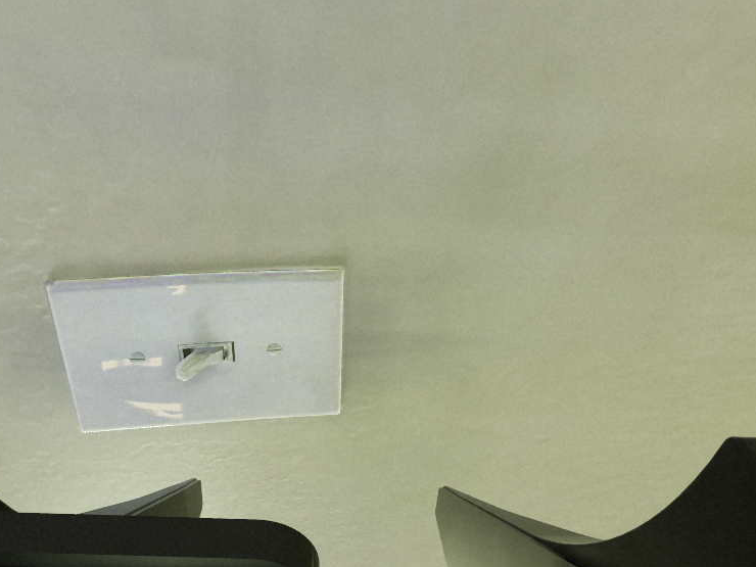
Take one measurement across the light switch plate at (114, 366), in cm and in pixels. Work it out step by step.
True span ~ 12.2 cm
Edge pixels: (62, 356), (342, 342)
Span in the image = sqrt((342 - 62)**2 + (356 - 342)**2) = 280 px
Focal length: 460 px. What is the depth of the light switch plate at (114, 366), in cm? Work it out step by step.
Distance from the camera = focal length * true span / span in the image = 460 * 12.2 / 280 = 20.0 cm
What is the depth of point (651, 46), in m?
0.18
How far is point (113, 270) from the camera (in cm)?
19.3
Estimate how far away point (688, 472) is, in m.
0.28
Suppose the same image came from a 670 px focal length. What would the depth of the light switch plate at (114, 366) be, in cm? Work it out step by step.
Distance from the camera = focal length * true span / span in the image = 670 * 12.2 / 280 = 29.2 cm
